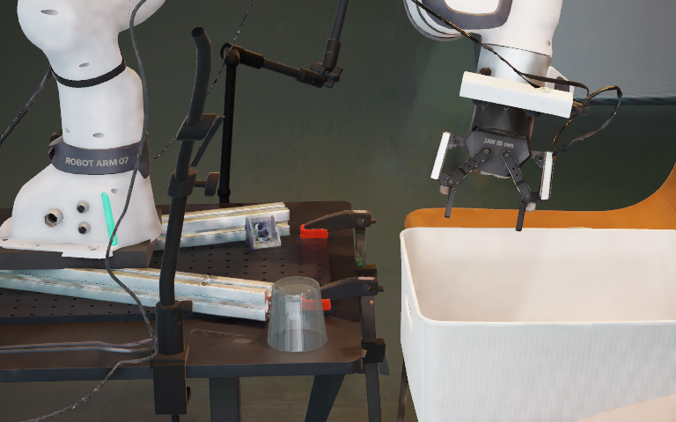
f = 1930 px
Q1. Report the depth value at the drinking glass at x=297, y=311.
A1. 2.41 m

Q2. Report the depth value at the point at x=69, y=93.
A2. 2.53 m

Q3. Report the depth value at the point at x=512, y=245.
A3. 2.49 m

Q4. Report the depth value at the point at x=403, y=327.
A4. 2.45 m

